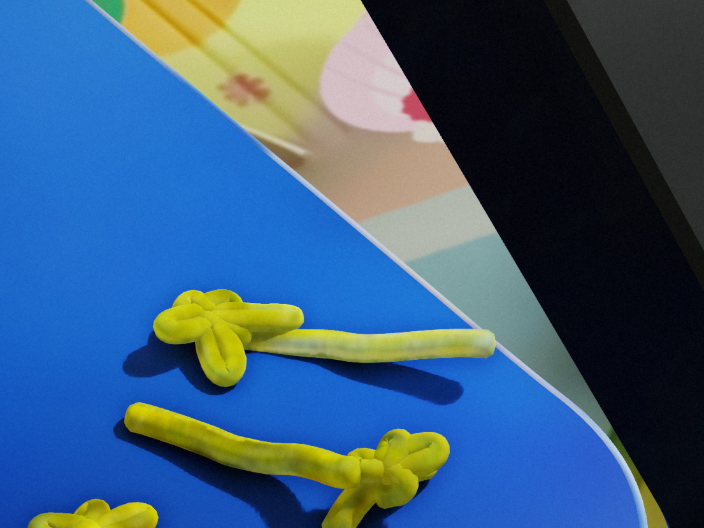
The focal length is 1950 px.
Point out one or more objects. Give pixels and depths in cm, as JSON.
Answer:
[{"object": "yellow flower", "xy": [359, 474], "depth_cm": 49.8}]

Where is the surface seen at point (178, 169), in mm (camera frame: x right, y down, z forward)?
(-53, -29, 595)

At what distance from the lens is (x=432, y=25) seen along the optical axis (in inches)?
11.25

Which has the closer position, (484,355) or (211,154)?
(484,355)

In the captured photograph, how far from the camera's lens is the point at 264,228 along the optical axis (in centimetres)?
58.0

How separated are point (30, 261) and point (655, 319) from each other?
0.985ft

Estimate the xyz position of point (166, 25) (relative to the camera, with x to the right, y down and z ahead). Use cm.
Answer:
(-9.8, -12.6, 103.3)

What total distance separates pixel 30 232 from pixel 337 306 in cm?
9.3

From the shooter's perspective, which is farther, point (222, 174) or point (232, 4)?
point (232, 4)

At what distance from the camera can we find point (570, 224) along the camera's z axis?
0.295 m

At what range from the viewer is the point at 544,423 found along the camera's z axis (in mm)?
537

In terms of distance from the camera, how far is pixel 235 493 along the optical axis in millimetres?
513

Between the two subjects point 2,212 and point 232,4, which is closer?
point 2,212

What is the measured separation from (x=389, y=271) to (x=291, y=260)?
2.9cm

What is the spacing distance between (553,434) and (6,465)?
148 mm

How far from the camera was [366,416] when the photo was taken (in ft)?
1.751

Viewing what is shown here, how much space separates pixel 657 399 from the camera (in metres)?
0.309

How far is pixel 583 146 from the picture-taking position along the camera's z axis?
28.4 cm
